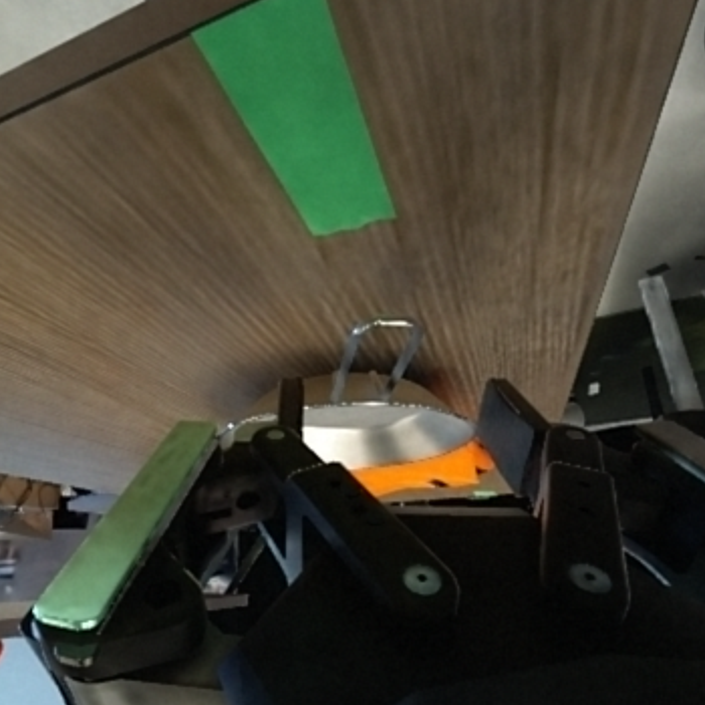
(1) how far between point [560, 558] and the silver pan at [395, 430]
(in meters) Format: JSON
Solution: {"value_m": 0.230}
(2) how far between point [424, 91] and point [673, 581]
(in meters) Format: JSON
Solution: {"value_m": 0.118}
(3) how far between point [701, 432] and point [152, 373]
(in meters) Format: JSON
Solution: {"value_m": 0.427}
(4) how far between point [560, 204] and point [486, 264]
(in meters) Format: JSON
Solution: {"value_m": 0.028}
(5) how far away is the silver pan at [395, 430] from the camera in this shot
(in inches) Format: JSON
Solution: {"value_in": 12.1}
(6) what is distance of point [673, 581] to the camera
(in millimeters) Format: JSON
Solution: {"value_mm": 114}
